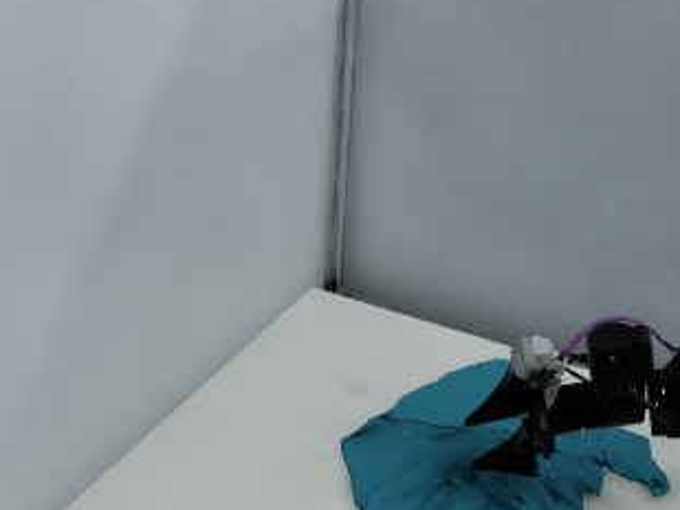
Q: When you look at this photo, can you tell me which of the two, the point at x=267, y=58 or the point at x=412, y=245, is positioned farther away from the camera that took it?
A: The point at x=412, y=245.
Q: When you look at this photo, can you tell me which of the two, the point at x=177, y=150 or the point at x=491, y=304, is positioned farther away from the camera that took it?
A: The point at x=491, y=304.
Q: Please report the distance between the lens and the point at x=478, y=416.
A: 817 mm.
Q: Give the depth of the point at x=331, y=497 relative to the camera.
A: 815 mm.
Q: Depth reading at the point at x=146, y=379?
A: 873 mm.
